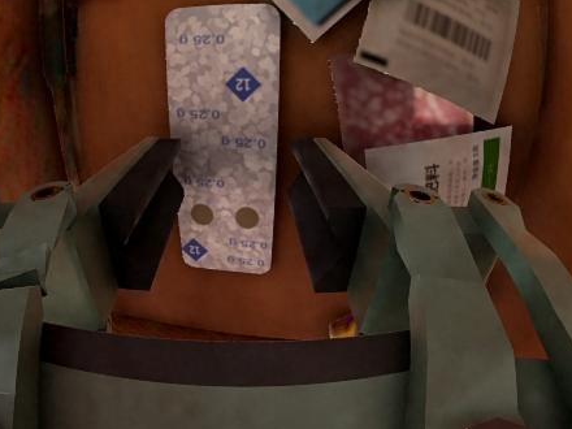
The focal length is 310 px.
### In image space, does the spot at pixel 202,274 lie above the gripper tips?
no

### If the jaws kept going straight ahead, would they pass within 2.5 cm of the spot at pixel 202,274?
no

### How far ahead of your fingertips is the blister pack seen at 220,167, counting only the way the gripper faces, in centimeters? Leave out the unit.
0.8

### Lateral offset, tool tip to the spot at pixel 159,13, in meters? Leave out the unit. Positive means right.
-0.027

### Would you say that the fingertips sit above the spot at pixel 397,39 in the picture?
no

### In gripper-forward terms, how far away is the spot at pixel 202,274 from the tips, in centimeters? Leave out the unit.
1.4

